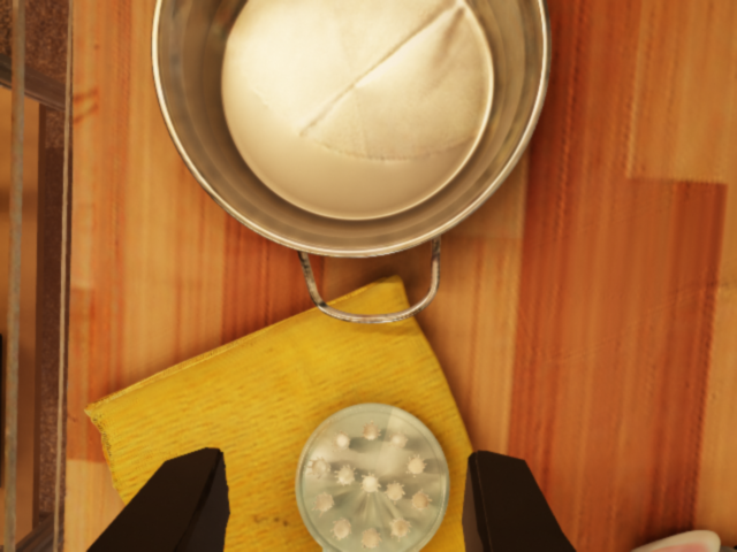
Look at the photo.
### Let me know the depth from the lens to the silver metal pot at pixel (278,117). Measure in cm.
16.8 cm

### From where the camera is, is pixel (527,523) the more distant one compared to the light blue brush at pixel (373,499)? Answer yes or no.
No

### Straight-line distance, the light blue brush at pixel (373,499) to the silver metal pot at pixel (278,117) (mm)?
110 mm

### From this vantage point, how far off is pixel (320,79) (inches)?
6.6 in

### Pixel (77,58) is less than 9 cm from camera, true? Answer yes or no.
No

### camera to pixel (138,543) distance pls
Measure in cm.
9.5 cm

